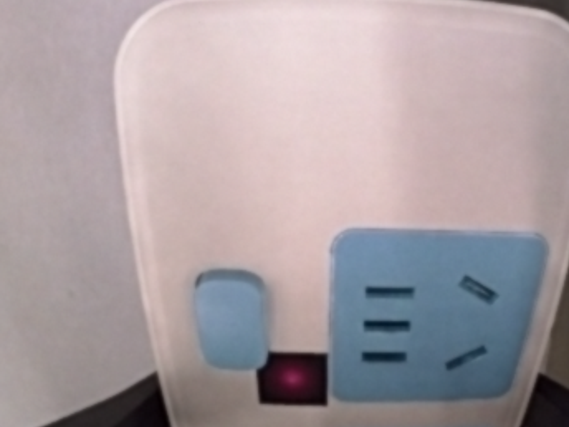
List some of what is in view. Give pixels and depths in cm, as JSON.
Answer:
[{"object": "white power strip", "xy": [341, 391], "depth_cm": 8.1}]

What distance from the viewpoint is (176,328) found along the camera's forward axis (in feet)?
0.260

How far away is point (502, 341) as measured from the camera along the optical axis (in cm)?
7.4

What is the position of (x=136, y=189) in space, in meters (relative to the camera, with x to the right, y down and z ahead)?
(-0.022, -0.004, 0.071)

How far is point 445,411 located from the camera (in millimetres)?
81

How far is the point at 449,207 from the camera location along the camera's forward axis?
6.7 cm

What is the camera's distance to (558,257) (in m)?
0.068

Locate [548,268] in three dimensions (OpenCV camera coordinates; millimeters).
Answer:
(42, 8, 69)

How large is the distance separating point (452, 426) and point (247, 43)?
0.247 ft

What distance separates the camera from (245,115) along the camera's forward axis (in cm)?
6.5

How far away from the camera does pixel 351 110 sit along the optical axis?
64 mm

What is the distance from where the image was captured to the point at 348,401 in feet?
0.268

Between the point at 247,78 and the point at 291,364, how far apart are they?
4.7cm

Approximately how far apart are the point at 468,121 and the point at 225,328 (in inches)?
1.87
